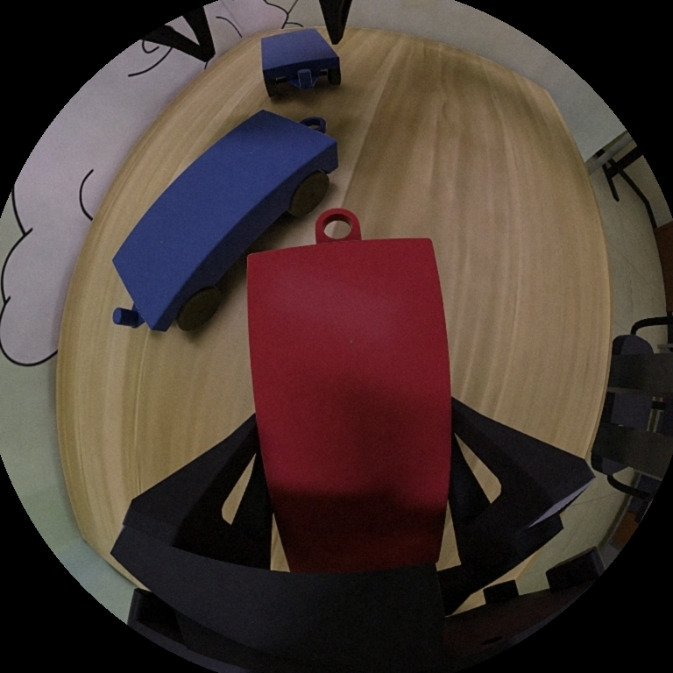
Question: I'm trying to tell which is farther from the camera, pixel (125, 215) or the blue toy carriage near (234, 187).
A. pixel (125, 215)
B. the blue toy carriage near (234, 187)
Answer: A

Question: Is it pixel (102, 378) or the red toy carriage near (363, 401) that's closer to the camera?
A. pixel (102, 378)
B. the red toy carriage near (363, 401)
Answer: B

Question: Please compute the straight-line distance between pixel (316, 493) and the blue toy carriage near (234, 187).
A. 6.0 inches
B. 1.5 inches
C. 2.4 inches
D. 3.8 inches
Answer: A

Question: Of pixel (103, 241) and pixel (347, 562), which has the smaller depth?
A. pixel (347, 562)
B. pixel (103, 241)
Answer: A

